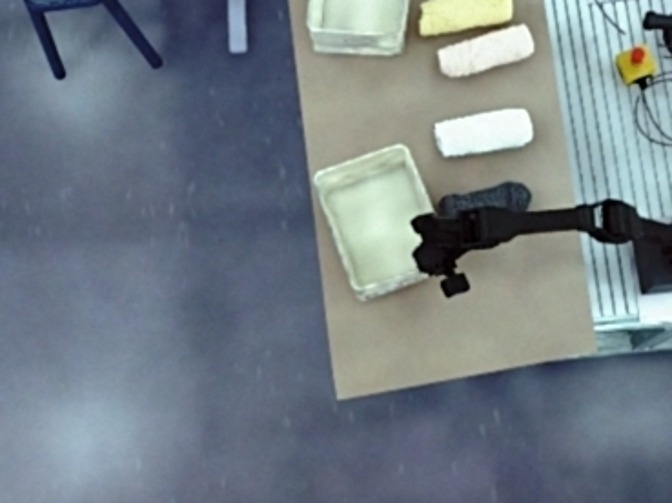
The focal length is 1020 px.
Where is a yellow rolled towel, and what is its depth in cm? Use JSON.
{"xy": [474, 4], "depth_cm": 240.3}
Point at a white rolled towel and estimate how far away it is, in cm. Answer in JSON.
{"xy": [478, 130], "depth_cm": 232.8}
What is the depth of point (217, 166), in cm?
339.7
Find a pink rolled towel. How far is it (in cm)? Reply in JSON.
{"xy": [490, 44], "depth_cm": 237.6}
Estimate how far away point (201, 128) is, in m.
3.432
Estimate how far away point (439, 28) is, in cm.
243.0
